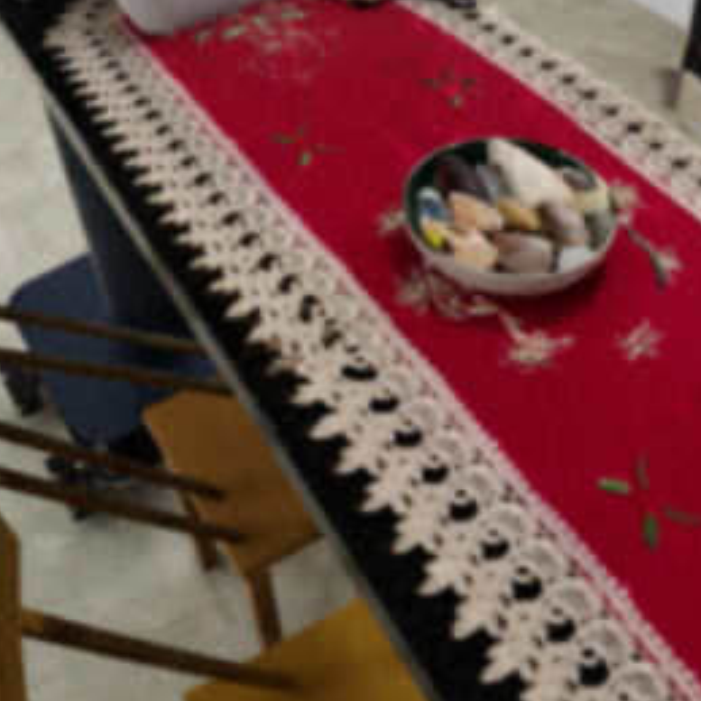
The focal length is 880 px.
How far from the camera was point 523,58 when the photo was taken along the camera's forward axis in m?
0.738

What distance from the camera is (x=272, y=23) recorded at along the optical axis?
0.798 meters

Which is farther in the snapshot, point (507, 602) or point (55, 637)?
point (55, 637)

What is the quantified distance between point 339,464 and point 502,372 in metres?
0.111

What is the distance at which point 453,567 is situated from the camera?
42.5 cm

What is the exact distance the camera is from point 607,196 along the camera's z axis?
1.877 feet

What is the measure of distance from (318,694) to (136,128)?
67.6 centimetres

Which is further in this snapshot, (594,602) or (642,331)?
(642,331)

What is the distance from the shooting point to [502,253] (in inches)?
21.20

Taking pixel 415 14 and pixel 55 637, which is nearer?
pixel 55 637

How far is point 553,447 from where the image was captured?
18.48 inches

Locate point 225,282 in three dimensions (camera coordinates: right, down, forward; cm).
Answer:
(-8.0, -4.4, 56.2)

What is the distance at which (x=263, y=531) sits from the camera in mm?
1143

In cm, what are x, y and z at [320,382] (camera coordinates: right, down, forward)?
(-1.7, 1.8, 50.3)

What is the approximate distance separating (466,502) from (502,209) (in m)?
0.206

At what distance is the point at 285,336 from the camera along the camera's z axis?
1.732ft
